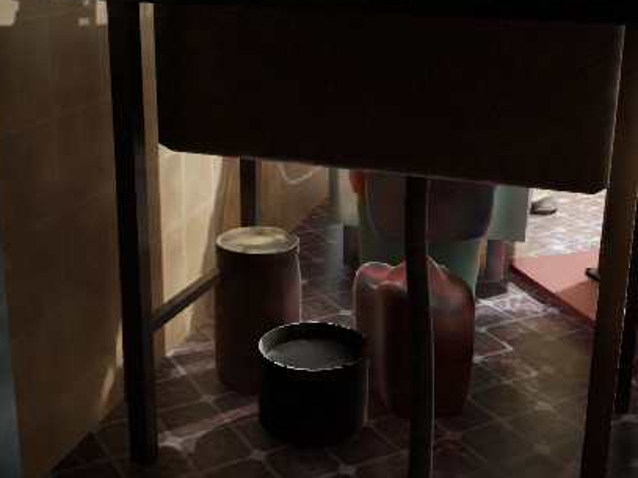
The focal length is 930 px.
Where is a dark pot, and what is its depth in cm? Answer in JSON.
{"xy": [304, 369], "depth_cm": 156.3}
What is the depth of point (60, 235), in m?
1.43
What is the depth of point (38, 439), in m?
1.43
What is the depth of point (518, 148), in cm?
120.9
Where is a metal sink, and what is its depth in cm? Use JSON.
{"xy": [303, 71], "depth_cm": 128.1}
